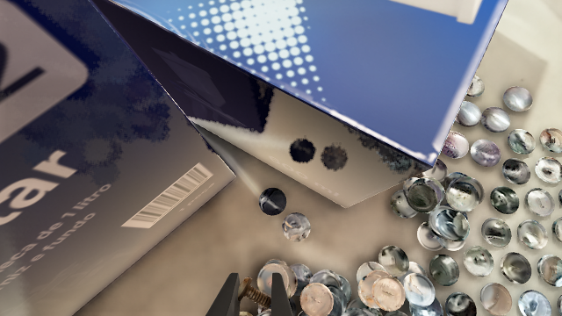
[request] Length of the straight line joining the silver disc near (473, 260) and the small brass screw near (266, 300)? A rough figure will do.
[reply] approx. 16 cm
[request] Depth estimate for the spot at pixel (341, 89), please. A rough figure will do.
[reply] approx. 9 cm
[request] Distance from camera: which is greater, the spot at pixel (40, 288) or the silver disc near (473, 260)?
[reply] the silver disc near (473, 260)
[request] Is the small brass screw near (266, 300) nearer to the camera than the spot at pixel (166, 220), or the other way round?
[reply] the small brass screw near (266, 300)
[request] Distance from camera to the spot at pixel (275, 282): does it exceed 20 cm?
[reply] no
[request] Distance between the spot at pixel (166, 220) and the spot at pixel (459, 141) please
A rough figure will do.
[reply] approx. 22 cm
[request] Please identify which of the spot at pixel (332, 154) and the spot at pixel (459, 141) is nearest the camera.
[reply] the spot at pixel (332, 154)
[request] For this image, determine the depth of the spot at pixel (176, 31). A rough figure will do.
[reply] approx. 10 cm
